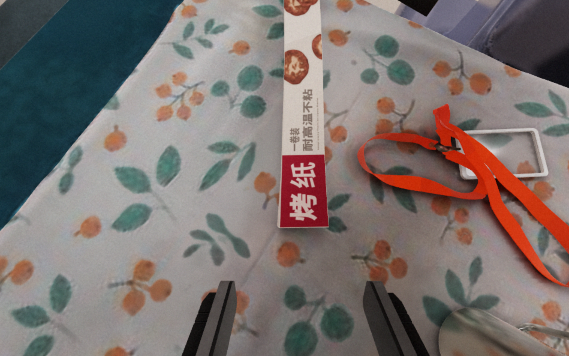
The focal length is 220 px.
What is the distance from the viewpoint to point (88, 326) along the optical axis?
0.739ft

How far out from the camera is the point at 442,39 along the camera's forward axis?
27.6 cm

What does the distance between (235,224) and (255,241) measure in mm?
28

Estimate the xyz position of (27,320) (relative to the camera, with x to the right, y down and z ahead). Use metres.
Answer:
(-0.261, 0.145, 0.227)

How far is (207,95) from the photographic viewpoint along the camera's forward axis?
0.27 meters

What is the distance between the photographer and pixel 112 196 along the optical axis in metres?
0.25

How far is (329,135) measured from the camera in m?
0.26

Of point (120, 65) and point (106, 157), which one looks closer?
point (106, 157)

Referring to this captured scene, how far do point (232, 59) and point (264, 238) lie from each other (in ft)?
0.74

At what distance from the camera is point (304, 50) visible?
0.736 feet

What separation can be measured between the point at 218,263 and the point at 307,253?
9.6 cm

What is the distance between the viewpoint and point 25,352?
222mm

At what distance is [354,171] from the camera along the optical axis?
249 mm

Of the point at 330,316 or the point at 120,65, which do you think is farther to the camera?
the point at 120,65

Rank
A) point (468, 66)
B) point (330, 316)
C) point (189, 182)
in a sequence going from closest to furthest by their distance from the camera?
point (330, 316) → point (189, 182) → point (468, 66)

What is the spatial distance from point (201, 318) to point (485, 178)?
0.29 meters

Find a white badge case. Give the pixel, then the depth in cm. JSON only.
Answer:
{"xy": [514, 143], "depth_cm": 24.7}

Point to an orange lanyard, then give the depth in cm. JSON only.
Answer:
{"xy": [473, 161], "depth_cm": 23.1}

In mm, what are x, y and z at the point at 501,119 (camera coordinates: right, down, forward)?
(262, -71, 258)
